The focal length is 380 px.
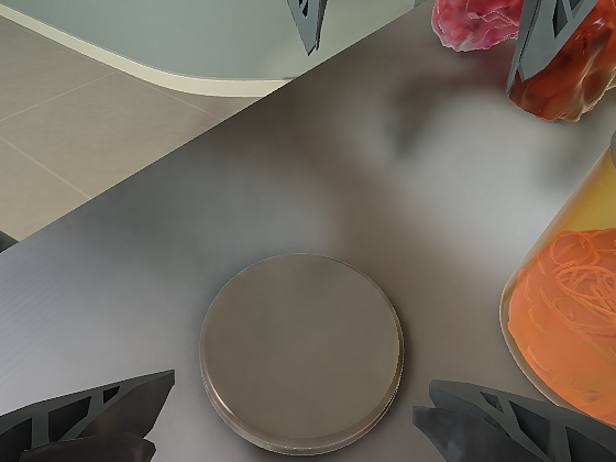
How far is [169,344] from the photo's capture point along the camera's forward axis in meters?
0.164

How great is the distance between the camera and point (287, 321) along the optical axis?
0.160 metres

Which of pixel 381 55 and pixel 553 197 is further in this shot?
pixel 381 55

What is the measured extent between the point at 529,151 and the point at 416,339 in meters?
0.181

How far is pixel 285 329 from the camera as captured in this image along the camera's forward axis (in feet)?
0.516

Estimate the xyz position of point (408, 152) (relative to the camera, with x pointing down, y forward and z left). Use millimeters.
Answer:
(-55, 263, -70)

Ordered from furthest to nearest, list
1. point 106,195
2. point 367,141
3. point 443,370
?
1. point 367,141
2. point 106,195
3. point 443,370

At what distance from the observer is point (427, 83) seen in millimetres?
332

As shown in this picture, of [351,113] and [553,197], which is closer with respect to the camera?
[553,197]

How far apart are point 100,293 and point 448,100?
0.287 metres

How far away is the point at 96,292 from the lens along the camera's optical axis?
0.180m

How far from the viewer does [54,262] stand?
0.190 metres

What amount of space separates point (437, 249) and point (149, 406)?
0.157 meters

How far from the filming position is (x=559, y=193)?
24.0 centimetres

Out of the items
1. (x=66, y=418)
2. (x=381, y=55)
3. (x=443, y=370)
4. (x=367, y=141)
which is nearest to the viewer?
(x=66, y=418)

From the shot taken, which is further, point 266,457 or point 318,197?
point 318,197

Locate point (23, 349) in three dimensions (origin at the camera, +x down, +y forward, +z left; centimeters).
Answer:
(5.0, 16.0, 12.0)

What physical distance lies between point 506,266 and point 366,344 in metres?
0.096

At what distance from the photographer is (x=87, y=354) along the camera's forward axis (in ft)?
0.524

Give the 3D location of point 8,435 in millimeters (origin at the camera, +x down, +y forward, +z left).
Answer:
(39, 72, 57)

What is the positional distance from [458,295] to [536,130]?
178 millimetres

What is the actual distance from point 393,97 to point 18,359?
11.64 inches

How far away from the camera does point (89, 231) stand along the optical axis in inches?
8.06
